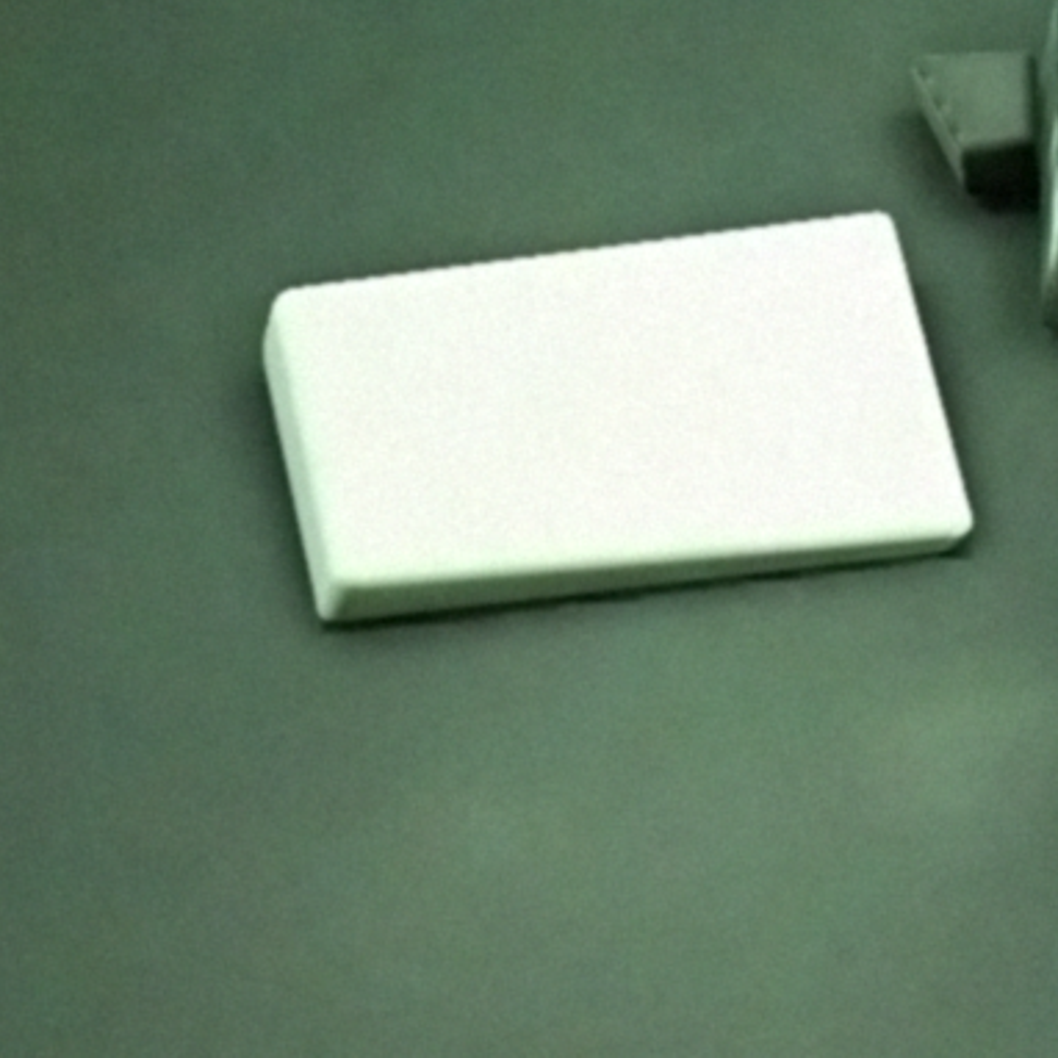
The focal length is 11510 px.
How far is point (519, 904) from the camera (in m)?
1.662
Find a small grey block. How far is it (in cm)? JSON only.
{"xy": [970, 114], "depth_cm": 178.0}
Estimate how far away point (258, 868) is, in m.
1.669
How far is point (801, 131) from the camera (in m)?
1.796
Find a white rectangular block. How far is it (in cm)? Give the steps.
Position in the image: (685, 347)
Endpoints: (285, 463), (933, 379)
Apparent span = √((933 − 285)² + (463 − 379)²) = 653 px
True span ≈ 9.8 cm
Distance from the camera = focal length × true span / apparent span = 11510 × 9.8 / 653 = 172.7 cm
